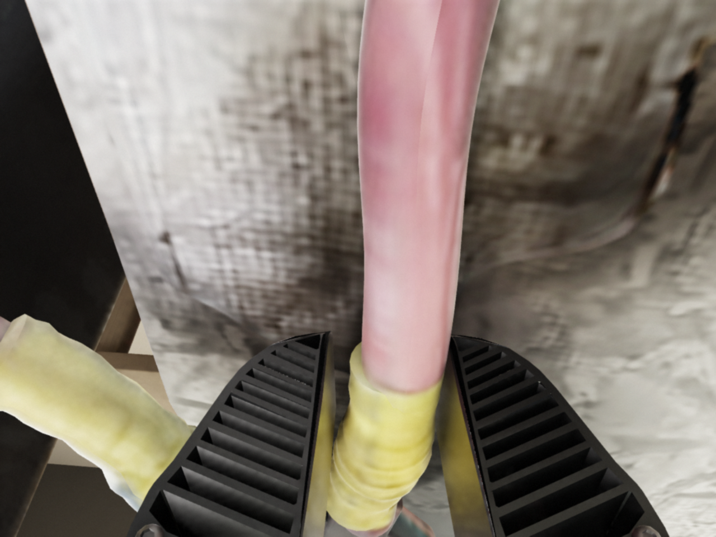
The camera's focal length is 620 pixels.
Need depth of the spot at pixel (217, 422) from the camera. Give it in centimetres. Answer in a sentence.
The spot at pixel (217, 422) lies at roughly 9.7 centimetres from the camera.

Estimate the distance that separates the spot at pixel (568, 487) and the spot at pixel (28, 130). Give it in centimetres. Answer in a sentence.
The distance of the spot at pixel (568, 487) from the spot at pixel (28, 130) is about 25.8 centimetres.

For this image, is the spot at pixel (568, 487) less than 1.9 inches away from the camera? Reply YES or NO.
NO

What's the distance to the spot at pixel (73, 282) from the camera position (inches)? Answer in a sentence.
The spot at pixel (73, 282) lies at roughly 11.9 inches from the camera.

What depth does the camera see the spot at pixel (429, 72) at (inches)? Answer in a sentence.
From the lens, the spot at pixel (429, 72) is about 2.6 inches away.

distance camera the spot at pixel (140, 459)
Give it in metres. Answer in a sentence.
In this image, the depth of the spot at pixel (140, 459) is roughly 0.120 metres.

